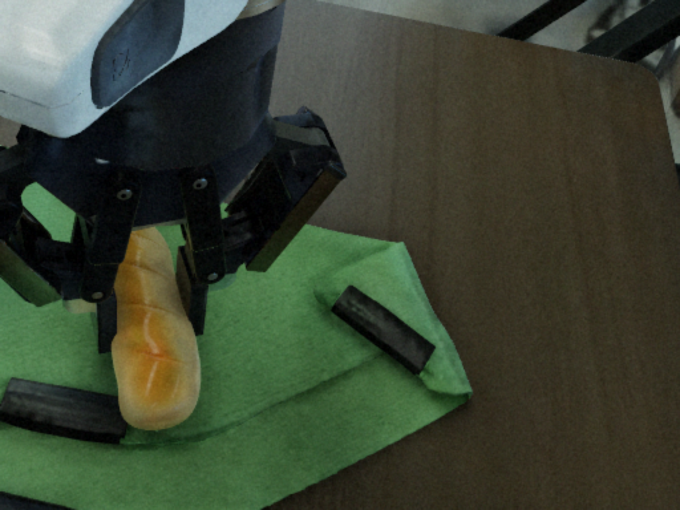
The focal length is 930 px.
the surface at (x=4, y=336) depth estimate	15.3 inches
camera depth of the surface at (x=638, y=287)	18.7 inches
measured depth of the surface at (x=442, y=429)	15.7 inches
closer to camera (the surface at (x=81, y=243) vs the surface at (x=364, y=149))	The surface at (x=81, y=243)
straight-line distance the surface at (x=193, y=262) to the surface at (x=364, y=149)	7.1 inches
